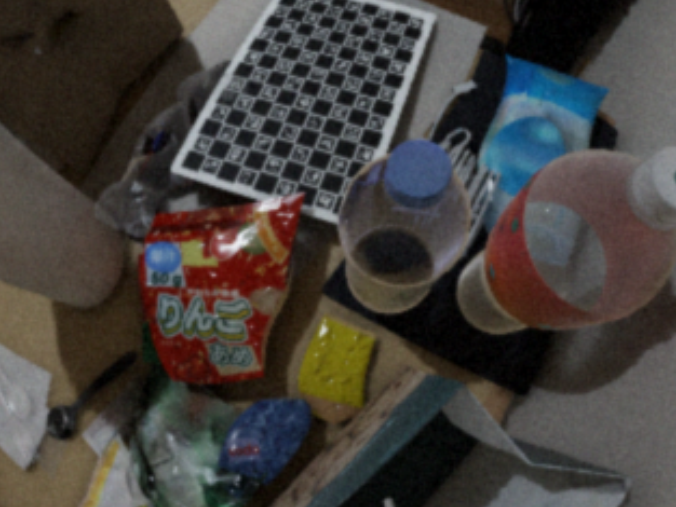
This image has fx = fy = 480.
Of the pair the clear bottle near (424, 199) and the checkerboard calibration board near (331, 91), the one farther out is the checkerboard calibration board.
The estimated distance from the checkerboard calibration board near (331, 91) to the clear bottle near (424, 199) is 12 inches.
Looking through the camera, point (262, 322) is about 16 inches away.
